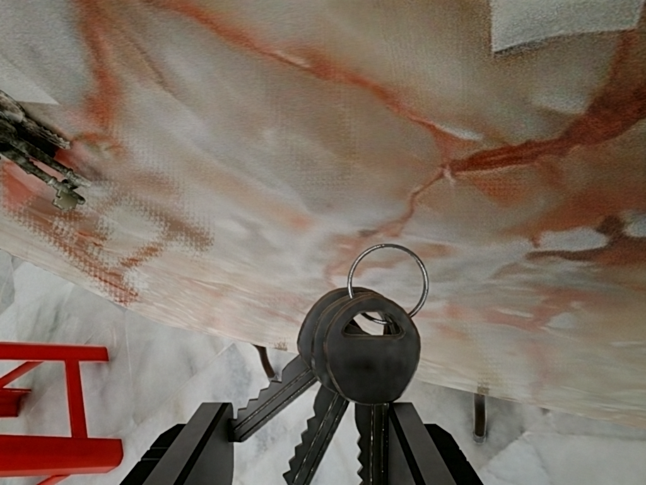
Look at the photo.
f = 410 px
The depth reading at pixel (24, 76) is 19 cm.
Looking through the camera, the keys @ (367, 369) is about 9 cm away.
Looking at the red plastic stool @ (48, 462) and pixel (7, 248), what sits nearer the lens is pixel (7, 248).
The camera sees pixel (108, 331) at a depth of 126 cm.
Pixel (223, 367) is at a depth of 108 cm.
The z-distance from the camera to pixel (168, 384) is 112 cm.
